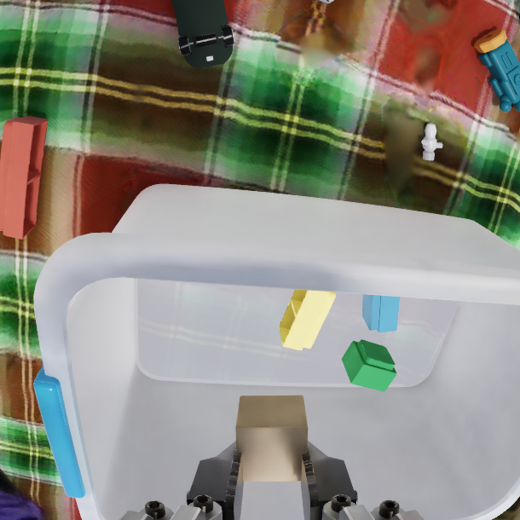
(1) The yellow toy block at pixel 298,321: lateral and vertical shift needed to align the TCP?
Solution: right: 0.02 m, then up: 0.04 m
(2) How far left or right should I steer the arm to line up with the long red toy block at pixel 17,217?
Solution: left: 0.14 m
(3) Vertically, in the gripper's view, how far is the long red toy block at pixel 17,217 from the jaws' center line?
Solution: up: 0.10 m
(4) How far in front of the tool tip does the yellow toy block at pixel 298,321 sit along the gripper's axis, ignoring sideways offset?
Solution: about 0.10 m
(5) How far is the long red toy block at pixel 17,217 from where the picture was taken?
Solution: about 0.22 m
